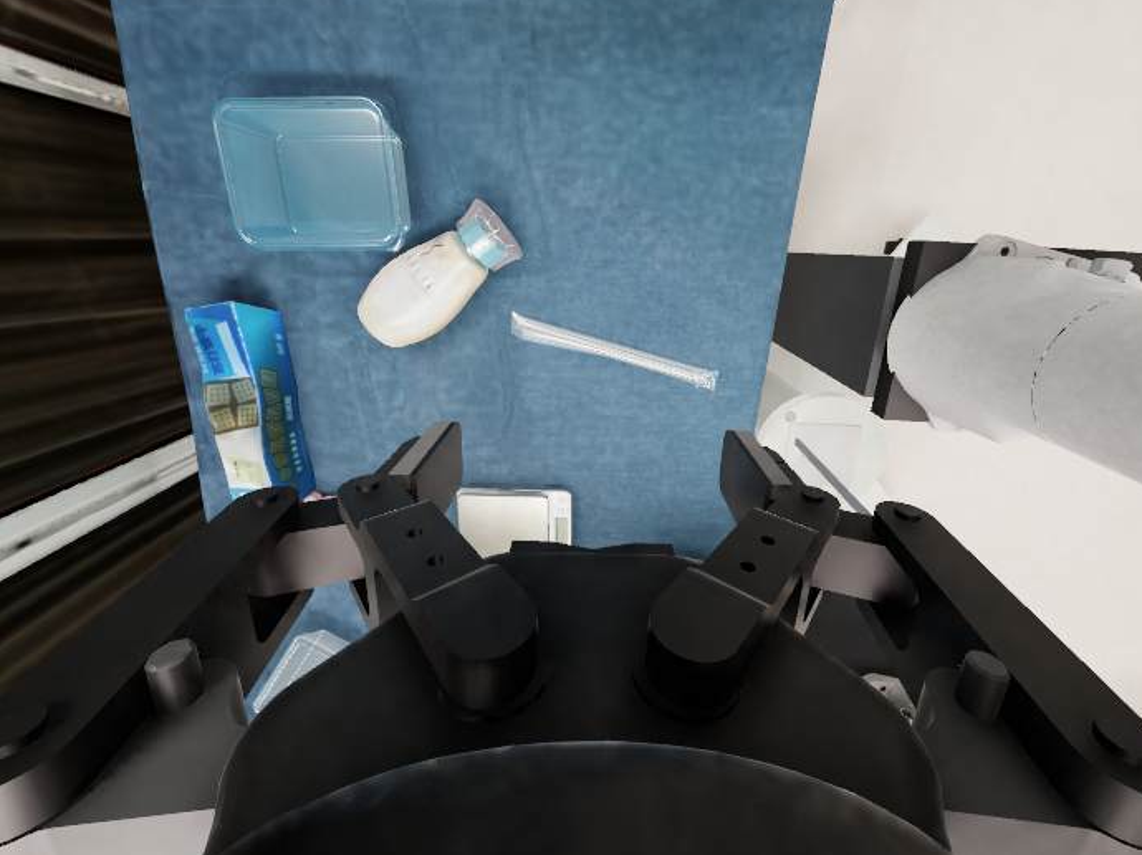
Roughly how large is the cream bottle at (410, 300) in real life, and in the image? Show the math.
Actual span ≈ 11.5 cm
Opposite edges: (374, 337), (463, 248)
Apparent span = √((463 - 374)² + (337 - 248)²) = 126 px
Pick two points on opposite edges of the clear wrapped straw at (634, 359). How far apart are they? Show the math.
Actual span ≈ 21.0 cm
Opposite edges: (511, 323), (716, 383)
Apparent span = √((716 - 511)² + (383 - 323)²) = 214 px
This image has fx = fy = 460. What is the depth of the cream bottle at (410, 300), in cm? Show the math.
Distance = focal length × actual span / apparent span = 460 × 11.5 / 126 = 42.0 cm
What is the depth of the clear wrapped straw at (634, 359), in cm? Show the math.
Distance = focal length × actual span / apparent span = 460 × 21.0 / 214 = 45.1 cm
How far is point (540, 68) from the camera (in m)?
0.40
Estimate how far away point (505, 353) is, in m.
0.47
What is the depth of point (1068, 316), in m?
0.30
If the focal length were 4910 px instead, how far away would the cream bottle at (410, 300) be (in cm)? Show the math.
Distance = focal length × actual span / apparent span = 4910 × 11.5 / 126 = 448.1 cm
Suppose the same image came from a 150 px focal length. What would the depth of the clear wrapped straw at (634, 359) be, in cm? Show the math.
Distance = focal length × actual span / apparent span = 150 × 21.0 / 214 = 14.7 cm
